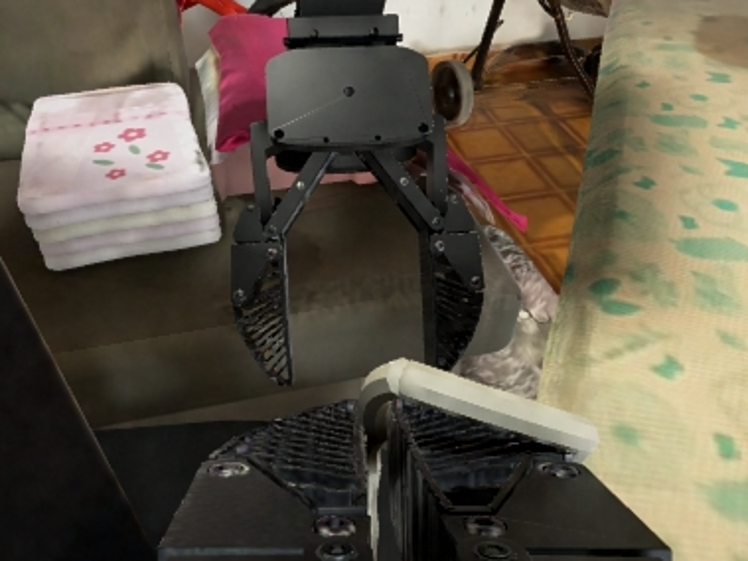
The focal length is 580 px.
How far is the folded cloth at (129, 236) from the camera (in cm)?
80.9
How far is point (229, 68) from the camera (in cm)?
102.2
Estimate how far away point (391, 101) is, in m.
0.276
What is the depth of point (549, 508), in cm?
7.6
